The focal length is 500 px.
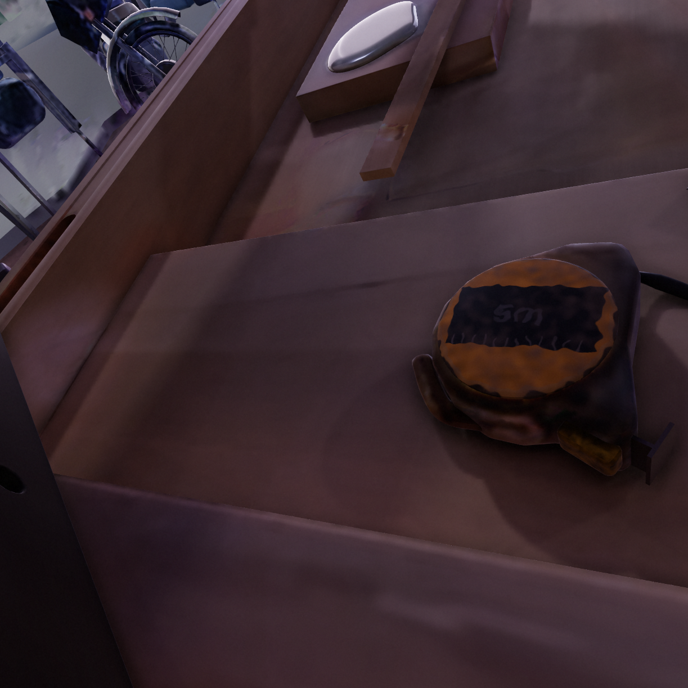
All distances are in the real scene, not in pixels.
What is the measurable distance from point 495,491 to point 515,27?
0.348m

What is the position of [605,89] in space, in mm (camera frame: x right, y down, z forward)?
(144, -140, 274)

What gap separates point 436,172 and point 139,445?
0.720 feet

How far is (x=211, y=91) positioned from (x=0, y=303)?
212 mm

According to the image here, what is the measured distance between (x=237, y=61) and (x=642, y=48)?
0.931 ft

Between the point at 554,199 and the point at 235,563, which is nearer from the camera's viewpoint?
the point at 235,563

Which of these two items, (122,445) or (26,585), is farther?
(122,445)

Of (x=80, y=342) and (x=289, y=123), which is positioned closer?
(x=80, y=342)

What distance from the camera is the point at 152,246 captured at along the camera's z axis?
0.320 metres

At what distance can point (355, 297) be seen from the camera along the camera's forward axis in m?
0.214

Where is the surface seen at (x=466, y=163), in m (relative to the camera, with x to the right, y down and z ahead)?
(0.071, -0.105, 0.288)

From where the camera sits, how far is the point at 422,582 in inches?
3.90

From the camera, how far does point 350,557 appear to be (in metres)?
0.108

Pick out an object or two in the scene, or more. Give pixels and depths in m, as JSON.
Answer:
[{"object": "orange tape measure", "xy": [530, 356], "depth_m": 0.130}, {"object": "thin wooden stick", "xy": [451, 5], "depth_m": 0.348}]

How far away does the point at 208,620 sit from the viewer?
113mm

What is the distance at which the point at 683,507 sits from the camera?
123 millimetres

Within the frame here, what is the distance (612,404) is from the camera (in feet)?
0.382

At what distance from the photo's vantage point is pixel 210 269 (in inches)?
10.90
